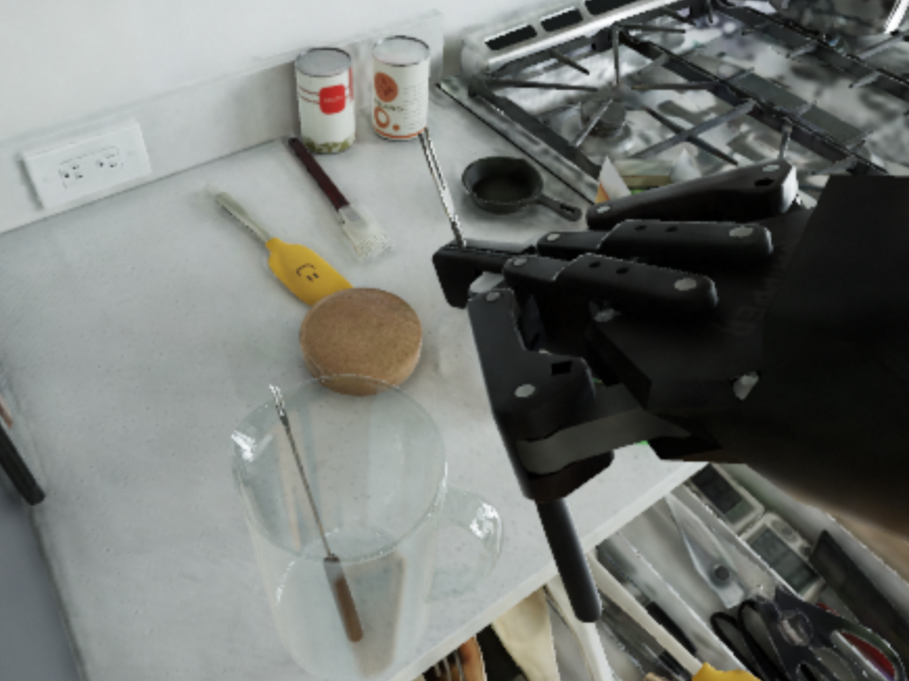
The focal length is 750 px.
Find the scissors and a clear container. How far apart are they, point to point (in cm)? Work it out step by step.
Scissors: pixel (774, 608), depth ≈ 67.4 cm
Clear container: pixel (368, 506), depth ≈ 56.5 cm
Gap across the image ≈ 38.1 cm
Depth gap = 67.4 - 56.5 = 10.9 cm
Total distance = sqrt(gap across the image^2 + depth gap^2) = sqrt(38.1^2 + 10.9^2) = 39.6 cm
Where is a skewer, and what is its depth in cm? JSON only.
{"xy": [575, 558], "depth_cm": 29.9}
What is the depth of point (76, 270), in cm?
80.2
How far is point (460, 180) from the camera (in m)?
0.922
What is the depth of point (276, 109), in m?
0.953
